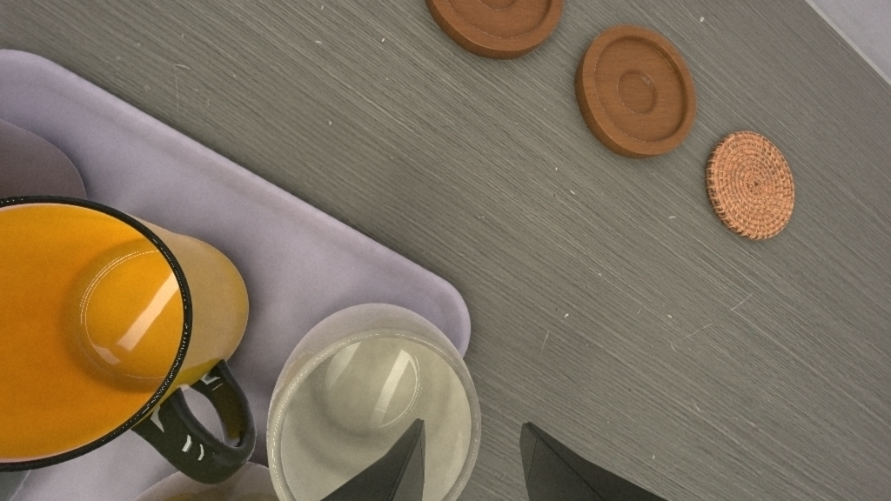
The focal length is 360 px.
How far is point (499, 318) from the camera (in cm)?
24.7
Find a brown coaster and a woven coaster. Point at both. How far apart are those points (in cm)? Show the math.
Brown coaster: at (629, 90), depth ≈ 29.2 cm
Woven coaster: at (752, 203), depth ≈ 30.7 cm
Difference across the image ≈ 14.4 cm
Depth difference = 30.7 − 29.2 = 1.5 cm
Total distance = √(difference across the image² + depth difference²) = √(14.4² + 1.5²) = 14.5 cm
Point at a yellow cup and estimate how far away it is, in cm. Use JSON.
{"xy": [169, 310], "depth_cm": 19.0}
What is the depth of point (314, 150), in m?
0.23
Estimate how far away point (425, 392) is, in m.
0.22
